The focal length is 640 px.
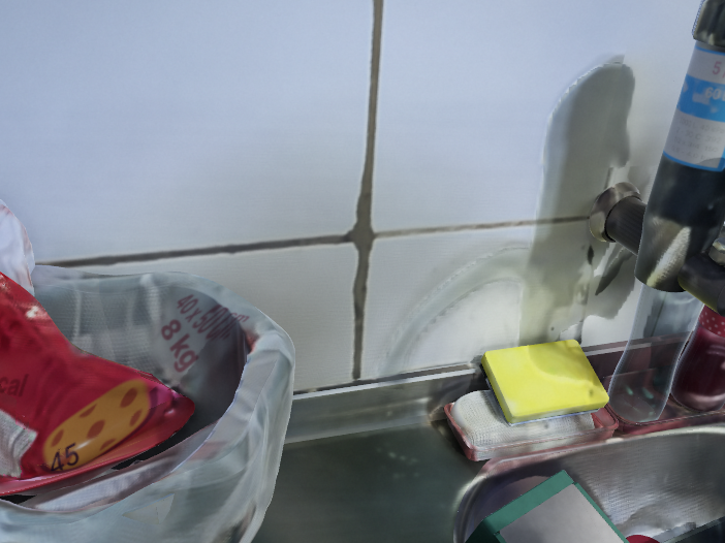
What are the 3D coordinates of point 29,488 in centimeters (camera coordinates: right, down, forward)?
(-20.6, 13.4, 39.4)

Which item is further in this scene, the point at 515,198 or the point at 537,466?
the point at 537,466

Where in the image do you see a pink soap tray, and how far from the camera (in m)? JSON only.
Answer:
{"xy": [613, 421], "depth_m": 0.654}

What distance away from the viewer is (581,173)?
1.944ft

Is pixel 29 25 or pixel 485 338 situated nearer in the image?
pixel 29 25

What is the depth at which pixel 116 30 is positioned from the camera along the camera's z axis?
429mm

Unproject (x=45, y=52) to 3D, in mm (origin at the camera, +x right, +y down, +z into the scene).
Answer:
(-208, -144, 423)

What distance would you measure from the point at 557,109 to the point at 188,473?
16.44 inches

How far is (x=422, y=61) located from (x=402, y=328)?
25.1 cm

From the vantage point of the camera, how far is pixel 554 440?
63.1cm

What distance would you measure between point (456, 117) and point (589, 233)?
0.647ft

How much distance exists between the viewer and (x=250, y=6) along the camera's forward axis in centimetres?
44.5

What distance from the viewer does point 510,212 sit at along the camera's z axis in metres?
0.591

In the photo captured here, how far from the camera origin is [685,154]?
479 millimetres

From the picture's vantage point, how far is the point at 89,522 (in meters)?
0.302

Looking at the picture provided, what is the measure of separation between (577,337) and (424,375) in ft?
0.587

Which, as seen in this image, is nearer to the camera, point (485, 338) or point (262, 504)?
point (262, 504)

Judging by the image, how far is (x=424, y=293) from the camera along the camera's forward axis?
610 millimetres
